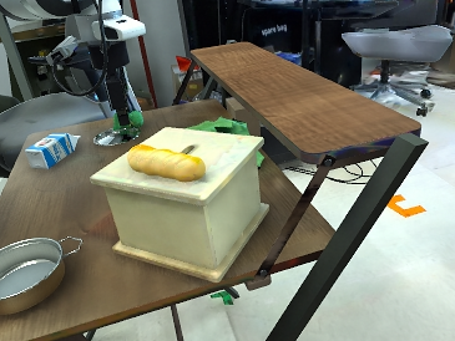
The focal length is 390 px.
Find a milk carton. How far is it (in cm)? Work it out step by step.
Position in the image: (41, 156)
Edges: (30, 163), (76, 135)
Apparent size = sqrt((76 - 30)^2 + (163 - 135)^2) = 54 px
Actual size: about 10.1 cm
Depth = focal length * actual size / apparent size = 390 * 10.1 / 54 = 72.9 cm
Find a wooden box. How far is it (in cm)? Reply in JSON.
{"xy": [196, 223], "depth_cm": 40.7}
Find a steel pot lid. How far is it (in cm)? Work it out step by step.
Position in the image: (122, 135)
Edges: (94, 138), (139, 135)
Apparent size = sqrt((139 - 94)^2 + (138 - 135)^2) = 45 px
Actual size: about 9.8 cm
Depth = focal length * actual size / apparent size = 390 * 9.8 / 45 = 84.9 cm
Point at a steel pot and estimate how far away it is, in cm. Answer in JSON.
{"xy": [34, 266], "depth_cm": 47.8}
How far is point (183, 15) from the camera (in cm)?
254.9
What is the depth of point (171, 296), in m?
0.415
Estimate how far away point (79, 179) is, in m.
0.672
